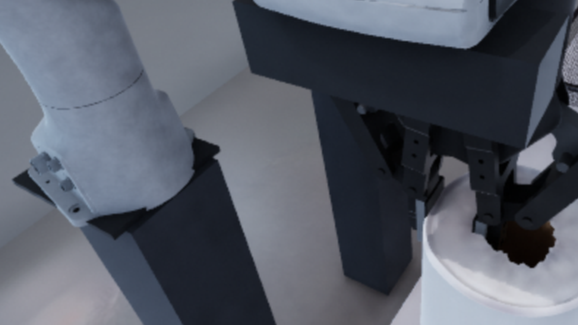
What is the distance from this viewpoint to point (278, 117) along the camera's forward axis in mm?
2065

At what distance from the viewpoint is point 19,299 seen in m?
1.595

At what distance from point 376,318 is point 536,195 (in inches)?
45.70

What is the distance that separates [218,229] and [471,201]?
49.0cm

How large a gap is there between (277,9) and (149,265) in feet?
1.807

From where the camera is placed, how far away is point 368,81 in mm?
143

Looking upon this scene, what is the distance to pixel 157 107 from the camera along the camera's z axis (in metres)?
0.609

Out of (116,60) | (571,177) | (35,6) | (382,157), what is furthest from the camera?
(116,60)

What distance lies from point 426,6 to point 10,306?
173.6 cm

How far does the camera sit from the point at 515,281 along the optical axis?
232 mm

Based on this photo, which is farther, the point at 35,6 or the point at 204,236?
the point at 204,236

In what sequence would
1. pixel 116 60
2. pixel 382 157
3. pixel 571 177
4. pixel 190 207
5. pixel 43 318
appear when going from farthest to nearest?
pixel 43 318, pixel 190 207, pixel 116 60, pixel 382 157, pixel 571 177

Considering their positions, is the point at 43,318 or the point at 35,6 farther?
the point at 43,318

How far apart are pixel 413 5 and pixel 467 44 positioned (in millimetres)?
15

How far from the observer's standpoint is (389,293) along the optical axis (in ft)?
4.437

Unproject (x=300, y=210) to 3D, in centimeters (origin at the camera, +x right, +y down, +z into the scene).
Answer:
(4.4, 15.1, 165.3)

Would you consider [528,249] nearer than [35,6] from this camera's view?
Yes

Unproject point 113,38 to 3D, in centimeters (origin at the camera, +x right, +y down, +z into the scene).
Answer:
(-16.8, -12.1, 53.3)

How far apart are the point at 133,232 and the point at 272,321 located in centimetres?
38.8

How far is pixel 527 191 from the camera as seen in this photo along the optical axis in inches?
9.22

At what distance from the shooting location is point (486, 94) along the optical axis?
0.121 m

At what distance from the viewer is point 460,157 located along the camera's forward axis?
0.758 feet

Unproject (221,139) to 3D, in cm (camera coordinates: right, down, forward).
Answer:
(-24.6, -8.6, 201.9)
